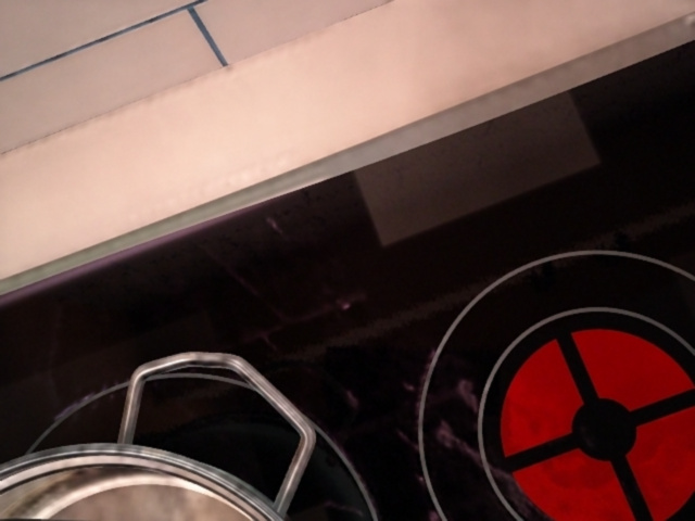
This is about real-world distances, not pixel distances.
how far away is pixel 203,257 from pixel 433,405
The 3D distance between pixel 433,405 and pixel 203,257 comes to 7 cm.

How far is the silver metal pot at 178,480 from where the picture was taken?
The distance between the lens and the silver metal pot at 178,480 is 16 cm.

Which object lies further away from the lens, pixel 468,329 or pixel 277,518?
Of pixel 468,329 and pixel 277,518, the one sitting further away is pixel 468,329.

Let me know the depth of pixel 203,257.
From where the picture was taken, pixel 203,257 is about 20 cm away.

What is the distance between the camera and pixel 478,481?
Pixel 478,481 sits 19 cm from the camera.

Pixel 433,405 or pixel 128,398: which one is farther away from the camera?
Of pixel 433,405 and pixel 128,398, the one with the larger depth is pixel 433,405.

